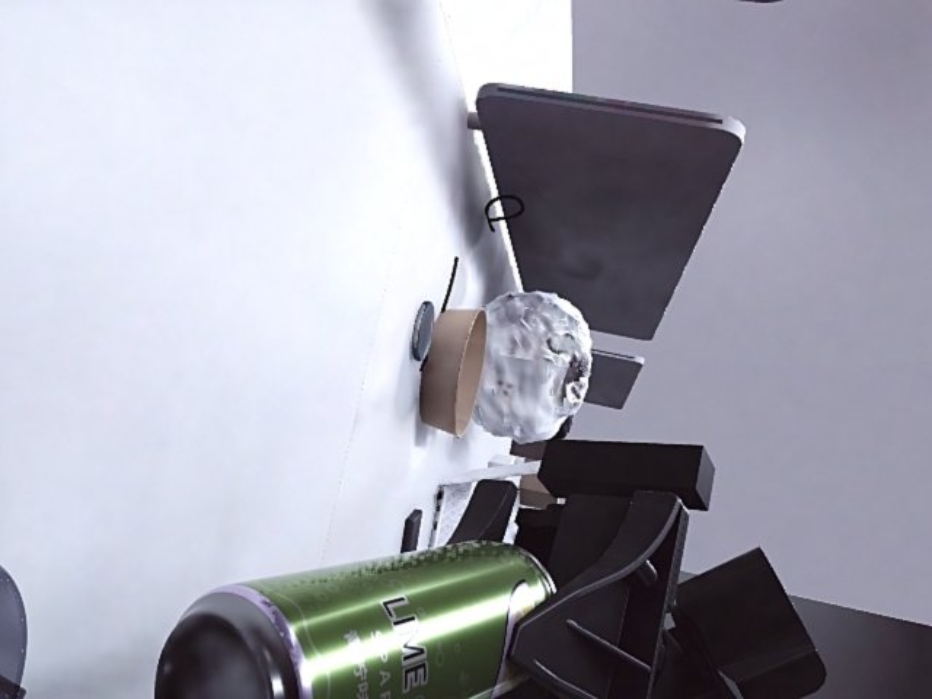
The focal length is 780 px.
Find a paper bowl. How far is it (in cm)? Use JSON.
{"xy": [466, 358], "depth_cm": 118.1}
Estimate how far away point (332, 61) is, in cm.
56.9
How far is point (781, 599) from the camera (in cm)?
38.7
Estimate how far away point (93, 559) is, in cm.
39.1
